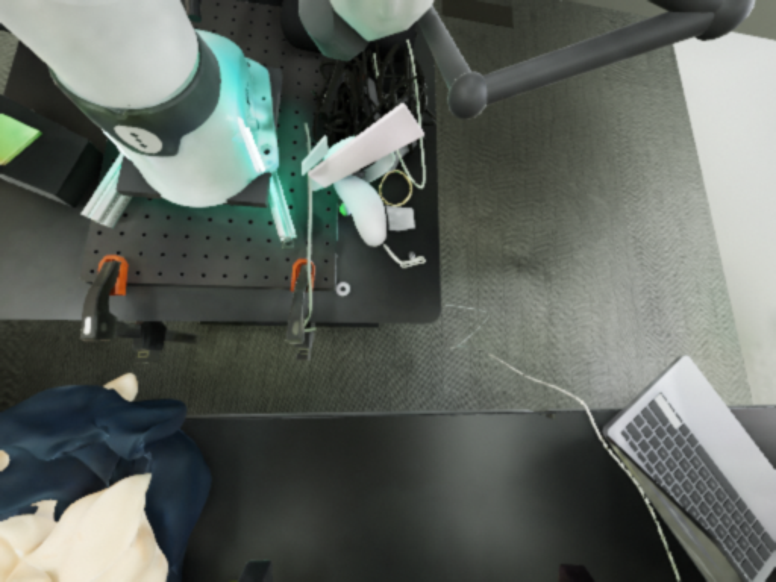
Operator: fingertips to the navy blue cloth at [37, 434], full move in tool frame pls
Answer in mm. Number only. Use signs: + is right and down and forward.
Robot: [-363, 69, 205]
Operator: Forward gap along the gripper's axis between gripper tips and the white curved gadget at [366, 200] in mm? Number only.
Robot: 303
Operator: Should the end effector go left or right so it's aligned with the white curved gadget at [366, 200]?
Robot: left
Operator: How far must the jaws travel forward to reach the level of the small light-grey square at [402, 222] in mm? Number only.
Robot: 360
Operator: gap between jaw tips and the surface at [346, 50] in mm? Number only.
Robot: 436
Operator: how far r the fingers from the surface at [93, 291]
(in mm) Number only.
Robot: 426
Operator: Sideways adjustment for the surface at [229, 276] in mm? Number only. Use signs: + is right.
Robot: -212
